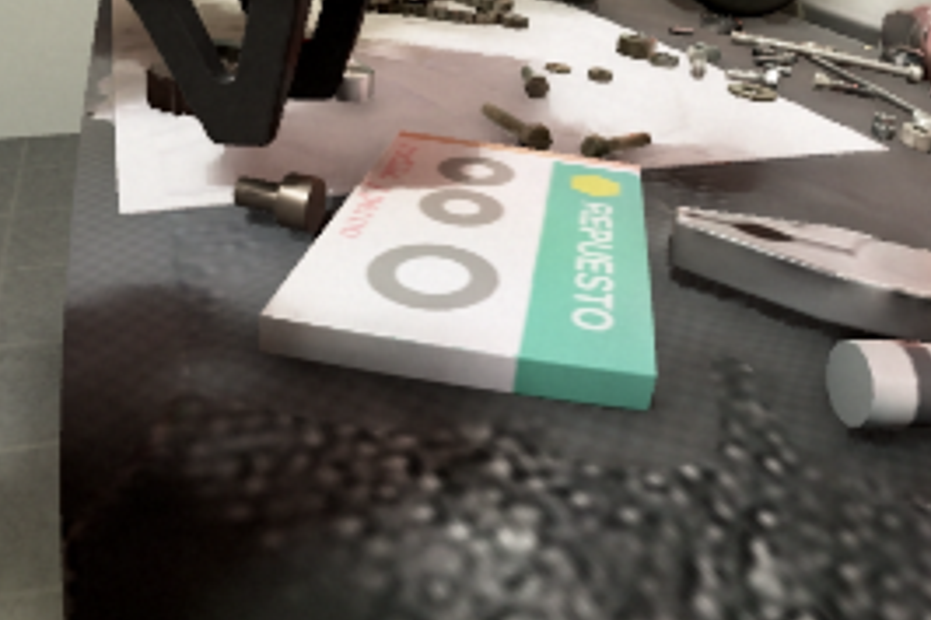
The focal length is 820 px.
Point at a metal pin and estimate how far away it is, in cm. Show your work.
Pixel: (292, 208)
Opposite edges: (234, 192), (324, 207)
Span in the image = sqrt((324 - 234)^2 + (207 - 192)^2) = 91 px
Actual span ≈ 2.1 cm
Distance = focal length * actual span / span in the image = 820 * 2.1 / 91 = 18.9 cm
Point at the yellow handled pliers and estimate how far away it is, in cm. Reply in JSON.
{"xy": [799, 278], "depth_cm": 15.9}
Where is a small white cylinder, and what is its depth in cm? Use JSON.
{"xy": [873, 401], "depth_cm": 12.2}
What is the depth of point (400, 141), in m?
0.221
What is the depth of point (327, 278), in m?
0.150
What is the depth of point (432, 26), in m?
0.403
